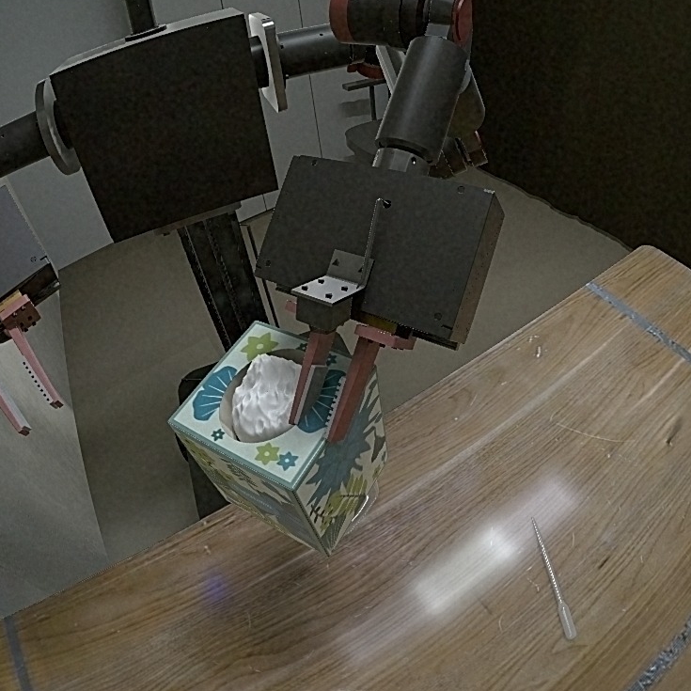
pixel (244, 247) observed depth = 43.5 inches
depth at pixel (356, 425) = 13.4 inches
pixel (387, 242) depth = 10.9 inches
